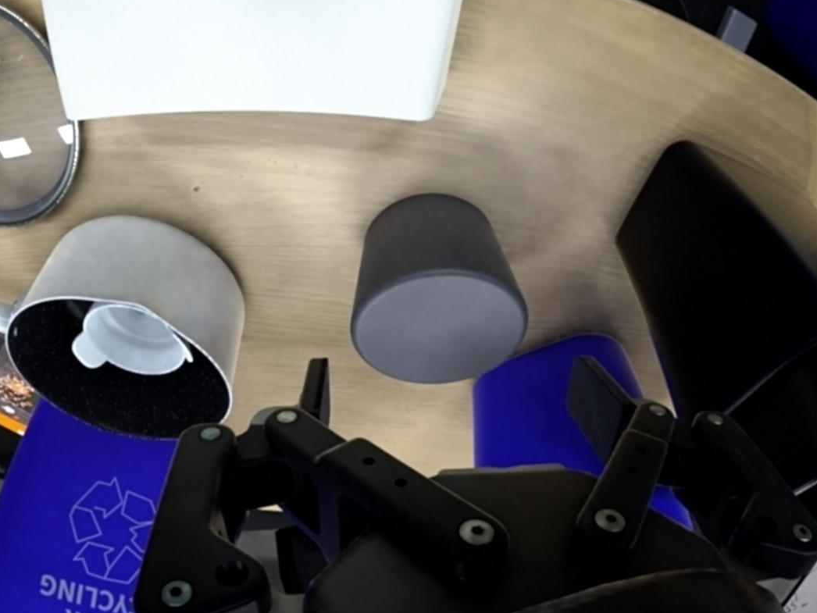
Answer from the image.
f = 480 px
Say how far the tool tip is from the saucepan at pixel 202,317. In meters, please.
0.164
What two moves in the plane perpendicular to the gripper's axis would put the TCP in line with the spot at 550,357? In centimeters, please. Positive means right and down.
12.1, 8.3
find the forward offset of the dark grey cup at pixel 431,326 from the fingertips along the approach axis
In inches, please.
3.2
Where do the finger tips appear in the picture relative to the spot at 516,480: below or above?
above
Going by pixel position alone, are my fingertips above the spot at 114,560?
yes
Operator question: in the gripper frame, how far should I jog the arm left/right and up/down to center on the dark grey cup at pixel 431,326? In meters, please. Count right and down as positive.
0.005, 0.017
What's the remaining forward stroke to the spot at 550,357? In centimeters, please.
18.2
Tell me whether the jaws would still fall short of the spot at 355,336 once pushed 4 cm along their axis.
yes
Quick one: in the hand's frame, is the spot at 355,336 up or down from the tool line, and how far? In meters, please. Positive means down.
0.025
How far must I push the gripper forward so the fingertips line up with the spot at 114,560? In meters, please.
0.102
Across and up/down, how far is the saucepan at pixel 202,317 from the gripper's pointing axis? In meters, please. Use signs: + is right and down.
-0.126, 0.018
